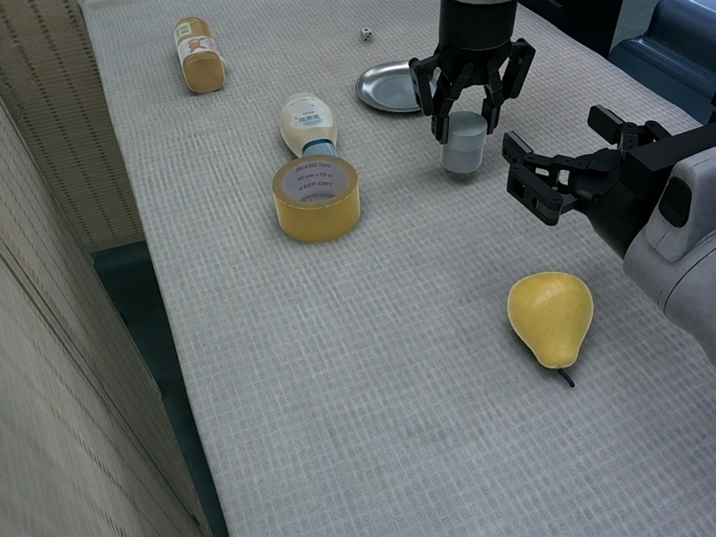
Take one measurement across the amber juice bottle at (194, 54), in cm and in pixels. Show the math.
Real size ≈ 5.8 cm
Edge pixels: (179, 59), (217, 49)
Apparent size = √((217 − 179)² + (59 − 49)²) = 39 px
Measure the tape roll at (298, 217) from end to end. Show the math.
Real size ≈ 9.3 cm
Edge pixels: (276, 206), (358, 190)
Apparent size = √((358 − 276)² + (206 − 190)²) = 84 px
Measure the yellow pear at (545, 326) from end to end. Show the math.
Real size ≈ 7.9 cm
Edge pixels: (537, 358), (559, 272)
Apparent size = √((559 − 537)² + (358 − 272)²) = 89 px
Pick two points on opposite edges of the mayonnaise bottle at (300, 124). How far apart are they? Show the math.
Real size ≈ 7.2 cm
Edge pixels: (280, 130), (333, 115)
Apparent size = √((333 − 280)² + (130 − 115)²) = 55 px
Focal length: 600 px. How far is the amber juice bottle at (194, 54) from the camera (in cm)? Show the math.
Depth = focal length × real size / apparent size = 600 × 5.8 / 39 = 89.2 cm
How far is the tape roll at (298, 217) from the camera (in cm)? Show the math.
Depth = focal length × real size / apparent size = 600 × 9.3 / 84 = 66.4 cm
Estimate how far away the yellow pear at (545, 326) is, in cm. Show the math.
Depth = focal length × real size / apparent size = 600 × 7.9 / 89 = 53.3 cm
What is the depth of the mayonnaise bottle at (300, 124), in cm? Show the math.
Depth = focal length × real size / apparent size = 600 × 7.2 / 55 = 78.5 cm
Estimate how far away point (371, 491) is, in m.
0.485
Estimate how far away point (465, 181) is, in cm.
74.2
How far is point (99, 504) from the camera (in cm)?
45.3
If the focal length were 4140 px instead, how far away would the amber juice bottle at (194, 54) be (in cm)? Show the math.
Depth = focal length × real size / apparent size = 4140 × 5.8 / 39 = 615.7 cm
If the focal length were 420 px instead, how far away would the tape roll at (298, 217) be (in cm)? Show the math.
Depth = focal length × real size / apparent size = 420 × 9.3 / 84 = 46.5 cm
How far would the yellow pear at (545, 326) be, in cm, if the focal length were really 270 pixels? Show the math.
Depth = focal length × real size / apparent size = 270 × 7.9 / 89 = 24.0 cm
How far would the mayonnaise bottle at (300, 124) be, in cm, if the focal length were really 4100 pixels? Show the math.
Depth = focal length × real size / apparent size = 4100 × 7.2 / 55 = 536.7 cm
